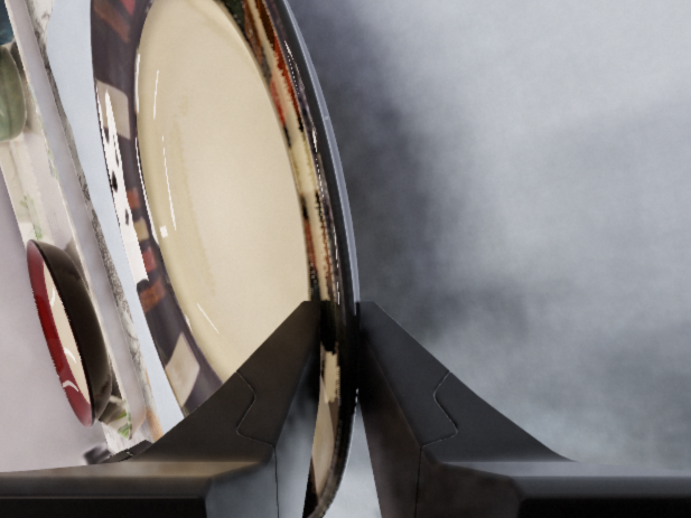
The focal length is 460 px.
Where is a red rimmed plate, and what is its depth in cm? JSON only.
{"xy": [77, 358], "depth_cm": 54.3}
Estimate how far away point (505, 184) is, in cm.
10.7
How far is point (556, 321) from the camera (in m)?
0.105
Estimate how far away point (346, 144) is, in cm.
14.4
